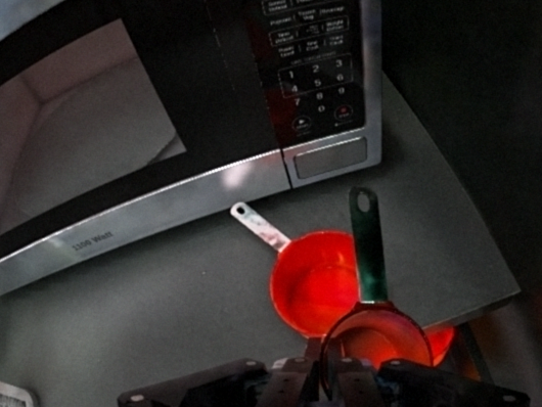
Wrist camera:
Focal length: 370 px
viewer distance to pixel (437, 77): 36.4 cm.
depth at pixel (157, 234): 42.1 cm.
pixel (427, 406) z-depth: 10.2 cm.
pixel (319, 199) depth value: 39.7 cm.
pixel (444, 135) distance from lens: 38.9 cm.
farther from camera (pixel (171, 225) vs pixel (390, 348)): Pixel (171, 225).
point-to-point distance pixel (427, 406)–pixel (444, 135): 35.5 cm.
